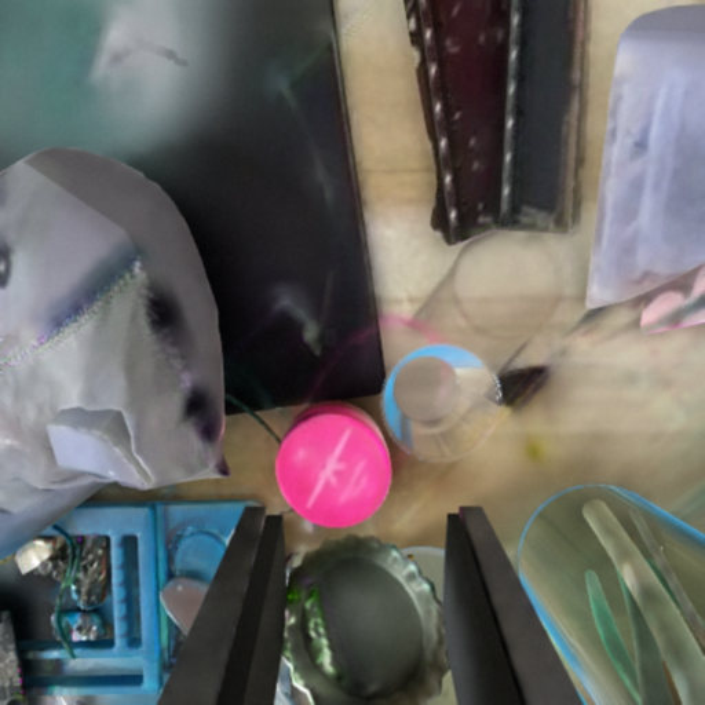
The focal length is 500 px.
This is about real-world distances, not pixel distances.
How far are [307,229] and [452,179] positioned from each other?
6.5 centimetres

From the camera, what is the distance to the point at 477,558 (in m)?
0.078

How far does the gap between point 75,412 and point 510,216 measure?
181 mm

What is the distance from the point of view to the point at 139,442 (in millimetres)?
160

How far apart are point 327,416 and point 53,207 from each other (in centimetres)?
11.8

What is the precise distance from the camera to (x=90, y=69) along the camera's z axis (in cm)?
21.5

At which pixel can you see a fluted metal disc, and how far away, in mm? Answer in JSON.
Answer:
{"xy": [387, 638], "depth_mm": 95}

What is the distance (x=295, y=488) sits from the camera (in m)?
0.195

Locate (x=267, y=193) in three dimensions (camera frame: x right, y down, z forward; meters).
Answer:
(-0.037, -0.069, 0.218)

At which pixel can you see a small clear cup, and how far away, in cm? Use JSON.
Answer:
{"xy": [445, 402], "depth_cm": 22.5}

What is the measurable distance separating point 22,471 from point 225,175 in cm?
14.2

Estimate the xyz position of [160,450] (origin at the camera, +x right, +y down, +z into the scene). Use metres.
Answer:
(-0.062, 0.032, 0.162)

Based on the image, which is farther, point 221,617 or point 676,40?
point 676,40

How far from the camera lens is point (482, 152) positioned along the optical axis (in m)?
0.216

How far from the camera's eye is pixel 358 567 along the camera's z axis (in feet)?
0.334

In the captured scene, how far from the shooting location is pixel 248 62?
0.215 metres

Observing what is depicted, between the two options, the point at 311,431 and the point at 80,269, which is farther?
the point at 311,431

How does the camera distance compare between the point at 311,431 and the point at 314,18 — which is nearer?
the point at 311,431

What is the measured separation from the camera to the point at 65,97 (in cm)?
21.6
